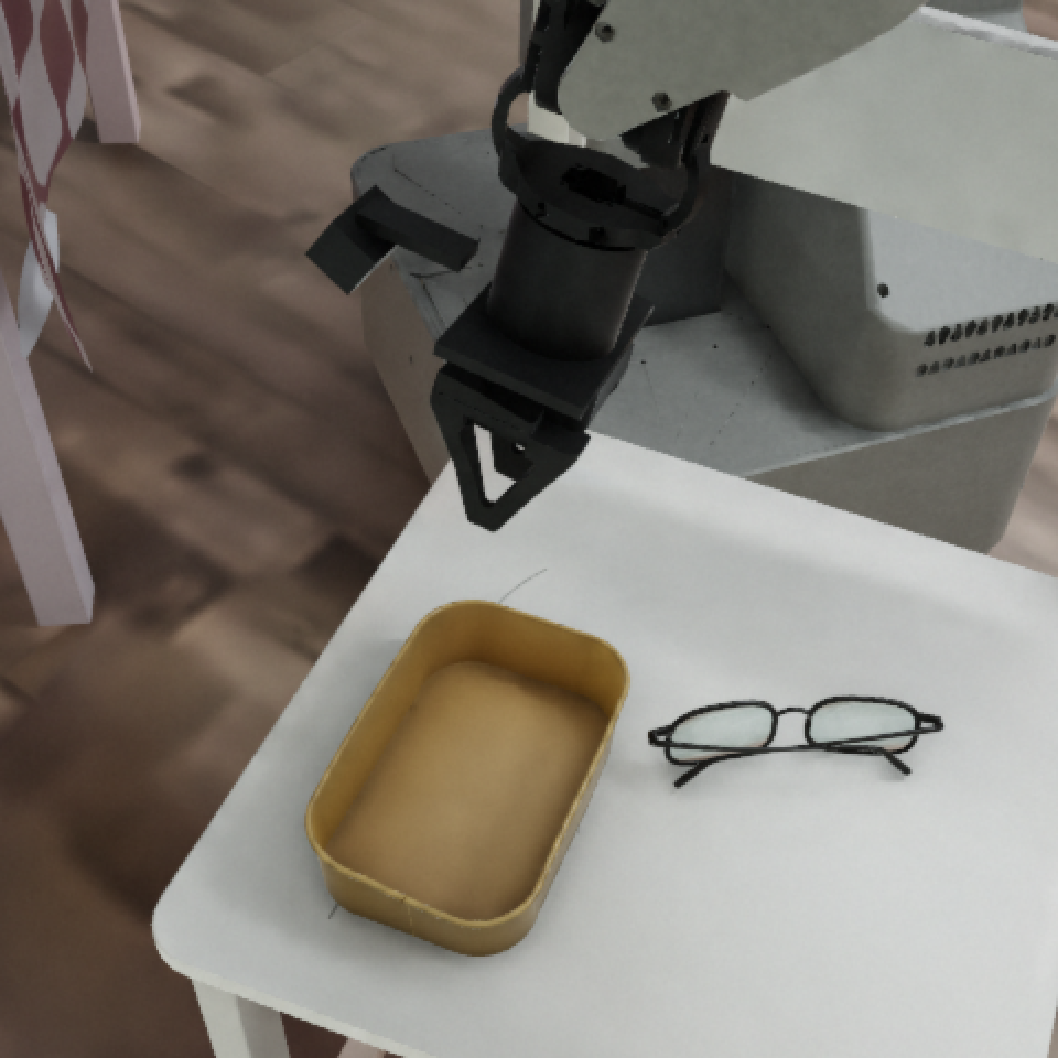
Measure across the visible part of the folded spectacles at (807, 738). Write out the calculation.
Physical span ≈ 14.3 cm
Opposite edges: (658, 747), (940, 730)
Span in pixels = √((940 - 658)² + (747 - 730)²) = 283 px
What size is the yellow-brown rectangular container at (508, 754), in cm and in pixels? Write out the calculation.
Physical span ≈ 17.2 cm
Opposite edges: (391, 927), (535, 615)
Span in pixels = √((535 - 391)² + (927 - 615)²) = 344 px
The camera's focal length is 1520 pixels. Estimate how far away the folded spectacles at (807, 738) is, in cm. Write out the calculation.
Depth = focal length · physical span / span in pixels = 1520 · 14.3 / 283 = 76.8 cm
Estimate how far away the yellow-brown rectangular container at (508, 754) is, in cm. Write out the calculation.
Depth = focal length · physical span / span in pixels = 1520 · 17.2 / 344 = 76.0 cm
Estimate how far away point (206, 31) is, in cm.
194.1
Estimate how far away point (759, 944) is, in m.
0.70
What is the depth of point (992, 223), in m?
0.74
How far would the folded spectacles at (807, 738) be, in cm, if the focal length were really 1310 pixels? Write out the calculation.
Depth = focal length · physical span / span in pixels = 1310 · 14.3 / 283 = 66.2 cm
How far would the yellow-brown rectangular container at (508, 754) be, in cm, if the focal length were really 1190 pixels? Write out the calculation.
Depth = focal length · physical span / span in pixels = 1190 · 17.2 / 344 = 59.5 cm
